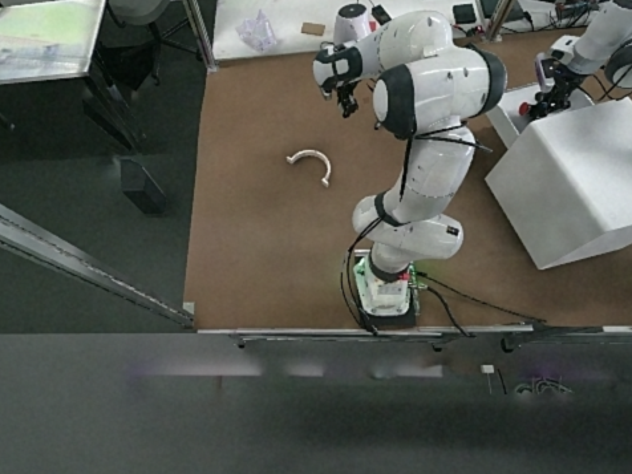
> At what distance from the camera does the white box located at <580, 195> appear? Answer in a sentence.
The camera sees the white box located at <580, 195> at a depth of 100.0 cm.
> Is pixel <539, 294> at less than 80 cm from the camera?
Nope.
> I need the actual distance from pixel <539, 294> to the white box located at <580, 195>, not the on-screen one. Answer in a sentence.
In the real scene, pixel <539, 294> and the white box located at <580, 195> are separated by 34.5 cm, point to point.
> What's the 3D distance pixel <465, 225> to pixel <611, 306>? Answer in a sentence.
Measured in 3D, the distance from pixel <465, 225> to pixel <611, 306> is 46.4 cm.
